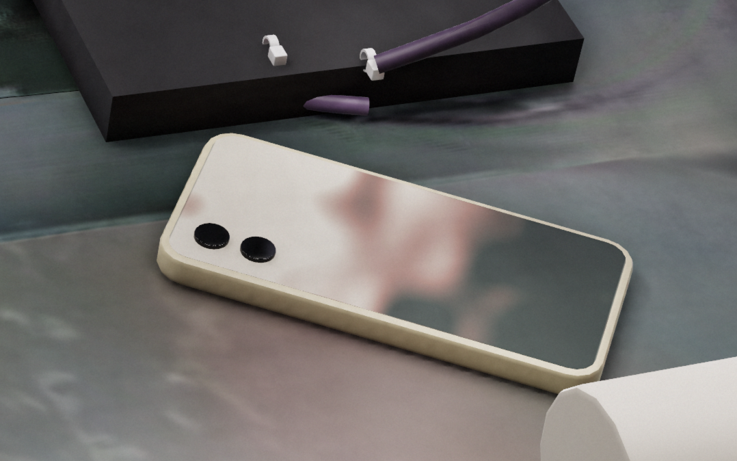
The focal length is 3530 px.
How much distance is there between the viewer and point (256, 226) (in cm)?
117.4

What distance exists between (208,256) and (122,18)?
117 mm

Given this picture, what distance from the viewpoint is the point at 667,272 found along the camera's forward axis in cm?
120.8

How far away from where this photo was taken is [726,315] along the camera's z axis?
1.196 m

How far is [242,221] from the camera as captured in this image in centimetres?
117.4

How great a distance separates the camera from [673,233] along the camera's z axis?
122.5 centimetres

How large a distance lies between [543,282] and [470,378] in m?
0.047

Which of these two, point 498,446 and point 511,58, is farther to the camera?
point 511,58

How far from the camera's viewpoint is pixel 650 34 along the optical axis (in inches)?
51.65

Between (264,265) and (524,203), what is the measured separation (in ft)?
0.365

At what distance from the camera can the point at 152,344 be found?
1.138 m

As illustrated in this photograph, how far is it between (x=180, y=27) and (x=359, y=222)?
106 millimetres

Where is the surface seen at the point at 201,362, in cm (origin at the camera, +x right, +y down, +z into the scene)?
(-5.4, 4.2, 113.5)

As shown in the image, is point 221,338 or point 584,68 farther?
point 584,68

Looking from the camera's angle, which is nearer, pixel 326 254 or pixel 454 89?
pixel 326 254

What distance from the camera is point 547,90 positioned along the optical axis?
1275mm

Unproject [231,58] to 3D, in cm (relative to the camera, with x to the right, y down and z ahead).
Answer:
(-4.8, -6.0, 122.6)

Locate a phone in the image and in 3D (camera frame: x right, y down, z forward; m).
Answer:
(437, 249), at (0.023, 0.006, 1.180)
